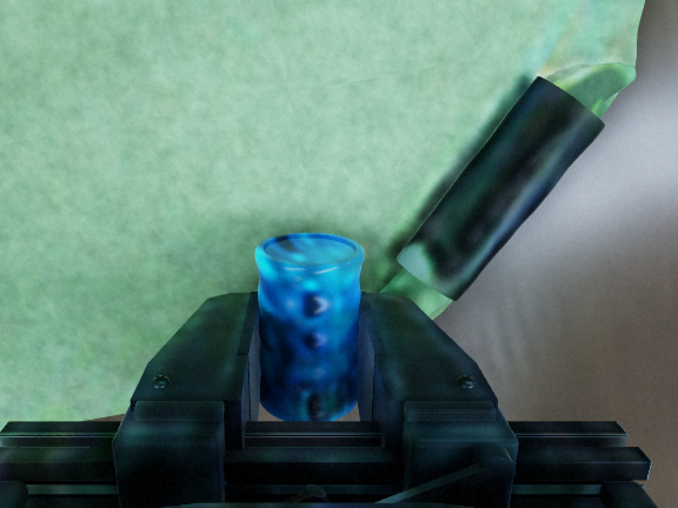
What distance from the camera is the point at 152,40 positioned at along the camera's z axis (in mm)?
117

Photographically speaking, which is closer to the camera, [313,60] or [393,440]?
[393,440]

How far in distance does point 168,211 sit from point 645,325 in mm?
120

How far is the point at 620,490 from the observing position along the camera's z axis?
86mm

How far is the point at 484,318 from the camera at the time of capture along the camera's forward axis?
147 mm

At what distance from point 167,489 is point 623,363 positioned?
0.122 metres

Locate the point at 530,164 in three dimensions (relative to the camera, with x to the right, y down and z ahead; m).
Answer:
(0.039, -0.019, 0.123)

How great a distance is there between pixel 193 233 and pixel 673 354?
0.408ft

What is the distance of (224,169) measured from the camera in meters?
0.127

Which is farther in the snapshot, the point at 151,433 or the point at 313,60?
the point at 313,60

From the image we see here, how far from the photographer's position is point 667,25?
127 mm

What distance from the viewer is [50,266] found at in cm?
13.1

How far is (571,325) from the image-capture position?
149 millimetres

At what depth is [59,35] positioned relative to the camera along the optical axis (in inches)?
4.56

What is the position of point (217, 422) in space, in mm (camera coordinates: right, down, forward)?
(-17, 24, 81)

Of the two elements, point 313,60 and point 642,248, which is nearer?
point 313,60

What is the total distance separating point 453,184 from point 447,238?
1.2cm
